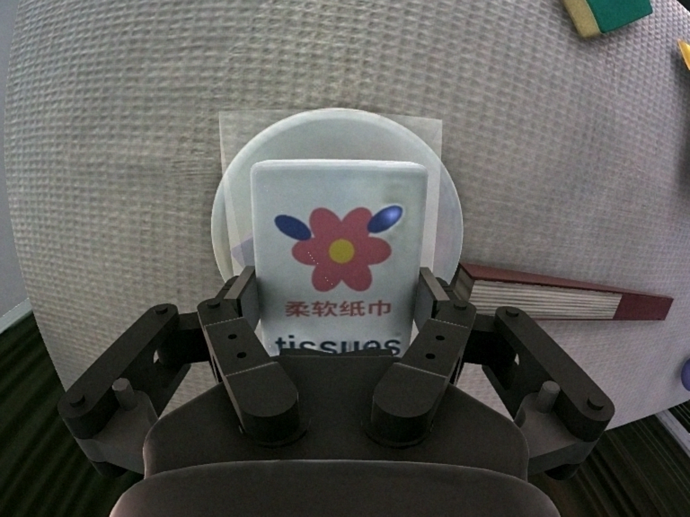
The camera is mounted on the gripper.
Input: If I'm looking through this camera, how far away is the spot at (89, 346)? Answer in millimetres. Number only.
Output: 266
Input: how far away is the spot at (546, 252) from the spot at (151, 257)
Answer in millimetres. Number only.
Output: 326
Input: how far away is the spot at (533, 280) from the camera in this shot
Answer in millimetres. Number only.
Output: 228
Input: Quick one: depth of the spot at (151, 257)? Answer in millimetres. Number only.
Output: 235
